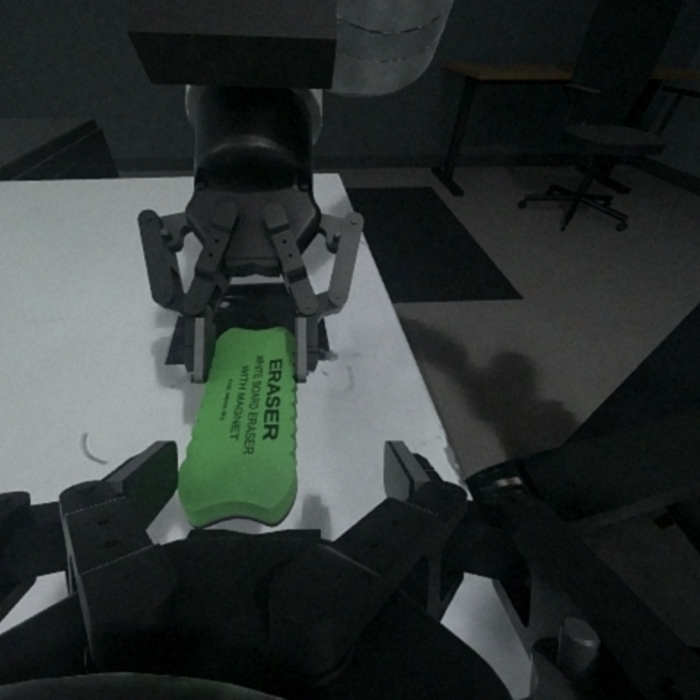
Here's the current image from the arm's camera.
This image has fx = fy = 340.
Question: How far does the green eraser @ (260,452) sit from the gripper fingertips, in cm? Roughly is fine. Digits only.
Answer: 2

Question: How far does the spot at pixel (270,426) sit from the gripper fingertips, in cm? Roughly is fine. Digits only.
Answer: 3

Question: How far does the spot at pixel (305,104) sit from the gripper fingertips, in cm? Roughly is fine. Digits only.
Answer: 21

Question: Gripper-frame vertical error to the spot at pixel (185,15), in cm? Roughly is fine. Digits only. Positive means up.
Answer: 19

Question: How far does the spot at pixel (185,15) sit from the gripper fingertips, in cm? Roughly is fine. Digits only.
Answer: 20

